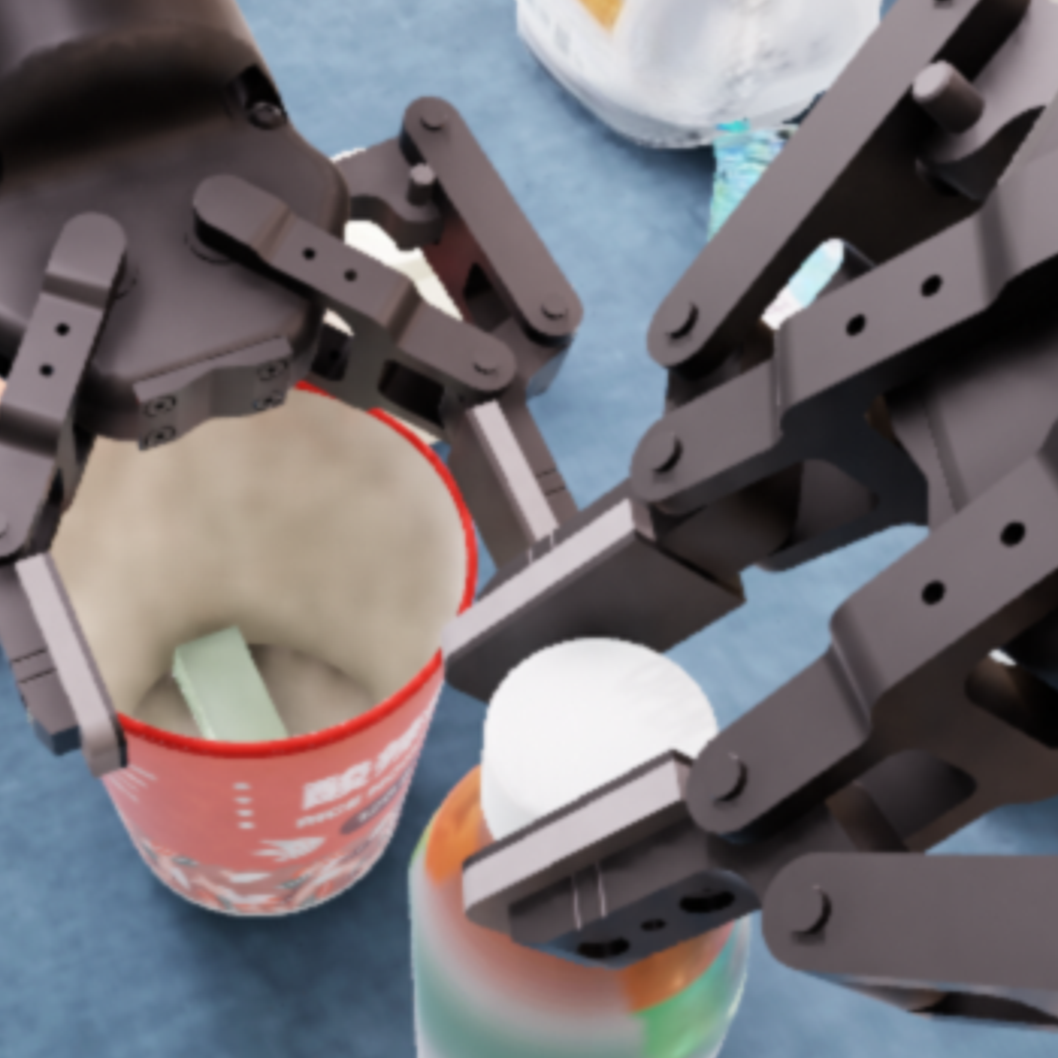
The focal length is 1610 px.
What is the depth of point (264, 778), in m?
0.367
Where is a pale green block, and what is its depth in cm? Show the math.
Location: (213, 666)
Edges: (193, 710), (259, 679)
Span in the image = sqrt((259 - 193)^2 + (710 - 679)^2) = 73 px
Real span ≈ 2.1 cm
Depth = focal length * real span / span in the image = 1610 * 2.1 / 73 = 46.3 cm
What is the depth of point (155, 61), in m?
0.298
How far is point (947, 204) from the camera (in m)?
0.197
